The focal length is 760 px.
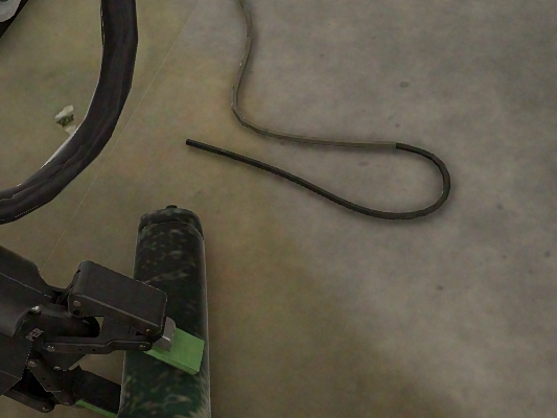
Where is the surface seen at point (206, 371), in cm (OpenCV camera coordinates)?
(-5.1, 11.4, 53.0)

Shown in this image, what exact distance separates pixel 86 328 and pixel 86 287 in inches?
1.77

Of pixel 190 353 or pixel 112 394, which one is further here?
pixel 112 394

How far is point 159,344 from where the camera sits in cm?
48.2

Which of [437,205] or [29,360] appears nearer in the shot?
[29,360]

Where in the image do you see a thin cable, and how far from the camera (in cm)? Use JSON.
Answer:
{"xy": [323, 142], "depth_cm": 67.1}

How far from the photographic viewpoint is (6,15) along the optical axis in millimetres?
777

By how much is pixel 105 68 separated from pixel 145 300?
6.03 inches

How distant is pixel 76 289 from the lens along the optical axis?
1.447 feet

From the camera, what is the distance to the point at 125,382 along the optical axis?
1.670ft

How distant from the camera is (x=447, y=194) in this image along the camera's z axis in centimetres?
63.1

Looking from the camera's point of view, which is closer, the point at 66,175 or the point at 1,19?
the point at 66,175

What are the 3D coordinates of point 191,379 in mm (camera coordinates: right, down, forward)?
(-58, 114, 506)

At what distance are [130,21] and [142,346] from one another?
0.670 ft

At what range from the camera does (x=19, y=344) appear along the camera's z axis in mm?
448

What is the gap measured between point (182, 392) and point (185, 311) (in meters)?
0.062

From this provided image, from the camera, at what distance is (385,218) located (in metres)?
0.628

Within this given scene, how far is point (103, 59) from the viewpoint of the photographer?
19.37 inches
